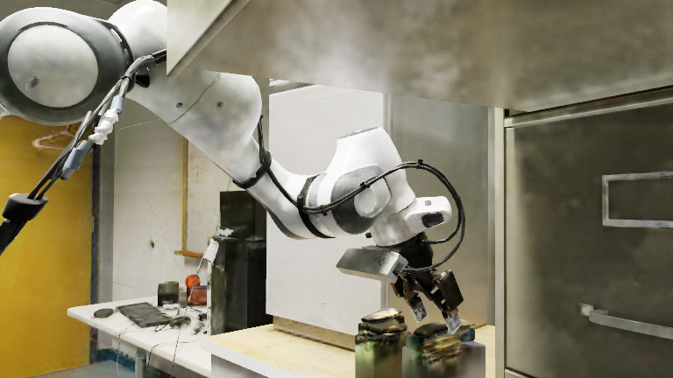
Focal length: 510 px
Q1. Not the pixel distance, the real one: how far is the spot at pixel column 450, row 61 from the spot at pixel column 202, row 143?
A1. Approx. 0.315 m

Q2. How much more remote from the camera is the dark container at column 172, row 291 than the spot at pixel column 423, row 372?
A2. Approx. 1.721 m

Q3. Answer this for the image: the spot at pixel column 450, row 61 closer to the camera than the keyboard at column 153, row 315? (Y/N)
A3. Y

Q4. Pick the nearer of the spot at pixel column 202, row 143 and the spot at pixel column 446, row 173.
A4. The spot at pixel column 202, row 143

